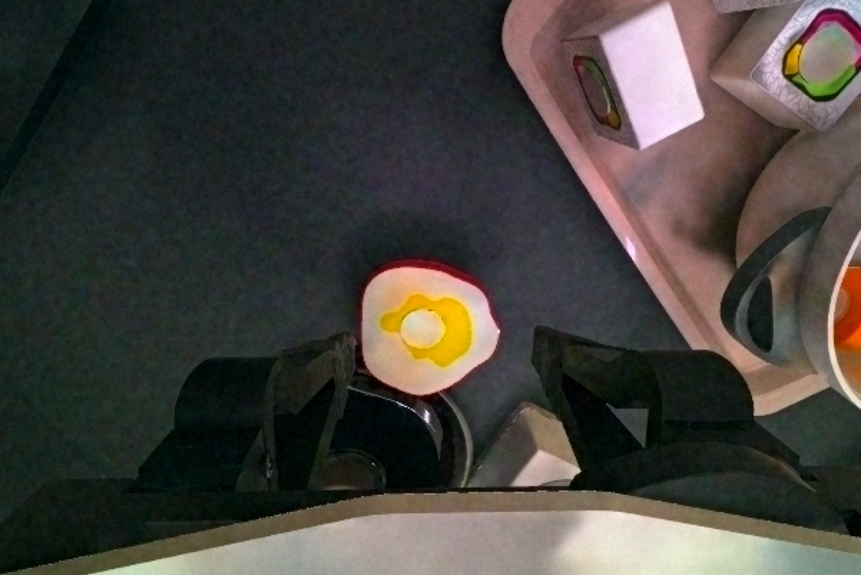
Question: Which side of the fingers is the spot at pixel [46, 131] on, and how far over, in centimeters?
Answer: 14.6 centimeters to the left

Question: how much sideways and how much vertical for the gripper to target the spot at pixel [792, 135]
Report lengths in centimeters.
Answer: 13.6 centimeters to the right, 7.7 centimeters up

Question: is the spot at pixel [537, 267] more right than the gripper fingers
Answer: yes

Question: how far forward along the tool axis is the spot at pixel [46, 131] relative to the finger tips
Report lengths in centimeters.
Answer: ~0.9 centimeters

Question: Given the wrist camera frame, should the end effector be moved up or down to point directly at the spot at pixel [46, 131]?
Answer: up

